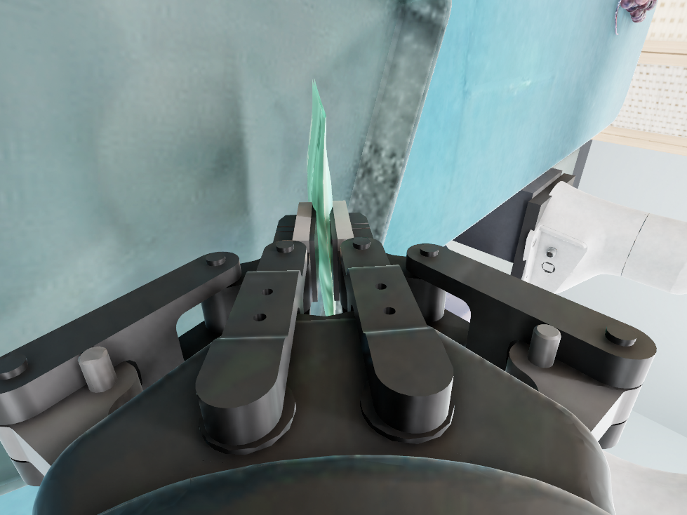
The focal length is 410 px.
In this image, the depth of point x=394, y=372 is roughly 0.062 m.
In this image, the depth of point x=109, y=30 is roughly 0.161 m.
In this image, the depth of point x=591, y=77 is roughly 0.679 m.
In this image, the depth of point x=518, y=52 is roughly 0.443 m.
In this image, the depth of point x=201, y=169 is roughly 0.212 m.
In this image, the depth of point x=310, y=423 is roughly 0.064 m.
